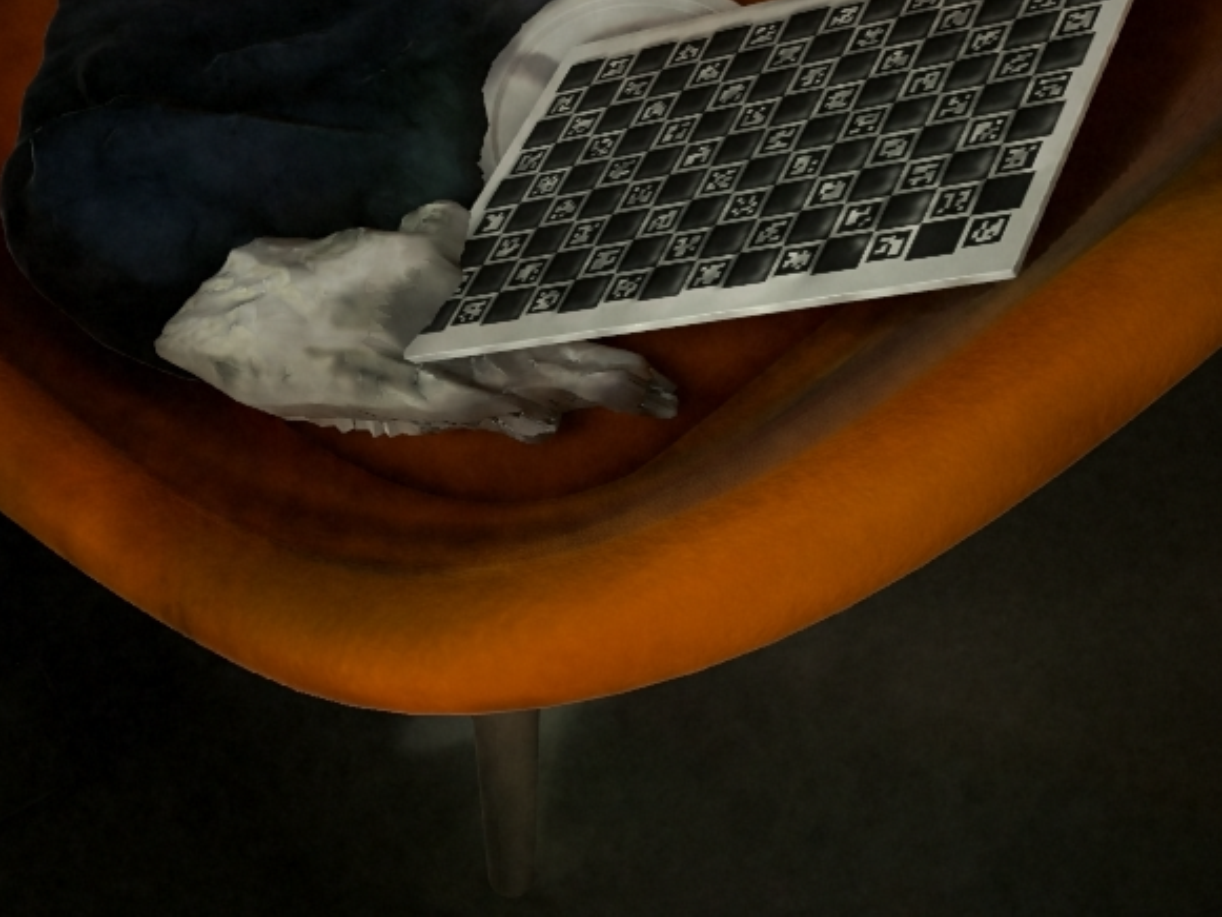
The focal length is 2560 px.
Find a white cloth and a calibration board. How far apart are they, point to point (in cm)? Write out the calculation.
White cloth: pixel (289, 324), depth ≈ 103.4 cm
Calibration board: pixel (646, 179), depth ≈ 106.1 cm
Offset across the image ≈ 15.7 cm
Depth offset = 106.1 − 103.4 = 2.7 cm
Straight-line distance = √(offset across the image² + depth offset²) = √(15.7² + 2.7²) = 15.9 cm
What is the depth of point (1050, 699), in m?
1.516
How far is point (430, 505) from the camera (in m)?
1.124
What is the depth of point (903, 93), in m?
1.003
